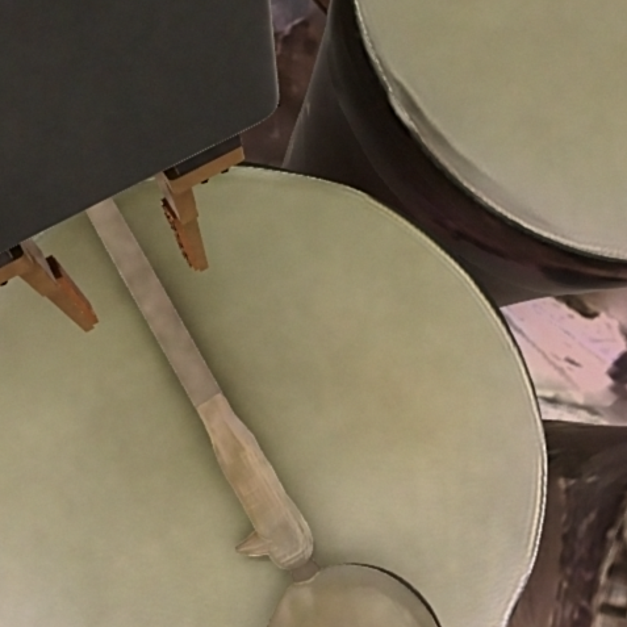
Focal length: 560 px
> When you look at this photo, can you tell me which of the two, pixel (17, 54) or pixel (521, 575), is positioned farther away from the camera that took it?
Pixel (521, 575), I'd say.
> i need the depth for pixel (367, 414)
It's 33.6 centimetres away.
> If I'm looking through this camera, how far away is pixel (15, 480)?
About 29.5 centimetres.
> Depth reading at pixel (529, 15)?
Roughly 40.7 centimetres.
